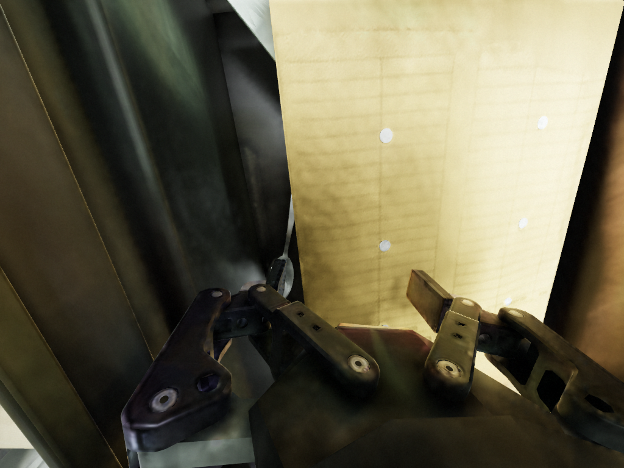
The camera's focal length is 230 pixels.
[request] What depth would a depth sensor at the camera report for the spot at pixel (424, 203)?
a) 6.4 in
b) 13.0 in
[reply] a
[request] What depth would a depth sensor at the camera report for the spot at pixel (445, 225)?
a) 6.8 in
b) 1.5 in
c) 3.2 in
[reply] a
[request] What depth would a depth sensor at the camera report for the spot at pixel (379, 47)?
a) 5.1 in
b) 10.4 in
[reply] a
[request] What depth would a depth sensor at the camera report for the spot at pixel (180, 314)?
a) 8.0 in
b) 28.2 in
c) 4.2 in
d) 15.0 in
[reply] c
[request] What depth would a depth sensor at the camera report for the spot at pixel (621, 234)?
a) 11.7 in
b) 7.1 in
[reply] b
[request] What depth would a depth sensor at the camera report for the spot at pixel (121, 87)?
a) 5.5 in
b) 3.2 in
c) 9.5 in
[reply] b
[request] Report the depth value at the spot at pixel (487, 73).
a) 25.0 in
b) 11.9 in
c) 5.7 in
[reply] c
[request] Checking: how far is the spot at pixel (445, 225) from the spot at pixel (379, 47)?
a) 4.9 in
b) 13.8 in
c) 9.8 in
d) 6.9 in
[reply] a
